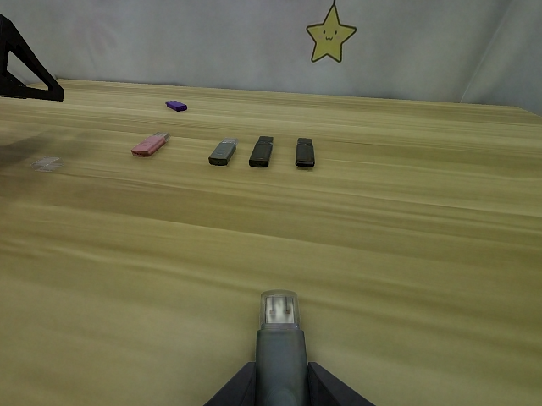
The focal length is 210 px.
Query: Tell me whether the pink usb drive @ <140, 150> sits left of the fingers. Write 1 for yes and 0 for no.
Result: 1
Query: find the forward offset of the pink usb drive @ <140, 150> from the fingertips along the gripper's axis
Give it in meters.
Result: 0.138 m
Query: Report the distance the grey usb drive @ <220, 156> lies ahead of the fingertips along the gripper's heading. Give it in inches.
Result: 5.1 in
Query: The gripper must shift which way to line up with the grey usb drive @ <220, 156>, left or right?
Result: left
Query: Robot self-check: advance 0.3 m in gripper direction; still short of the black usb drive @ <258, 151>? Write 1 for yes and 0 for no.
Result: 0
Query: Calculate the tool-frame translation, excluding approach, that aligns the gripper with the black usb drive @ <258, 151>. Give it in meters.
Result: 0.016 m left; 0.119 m up
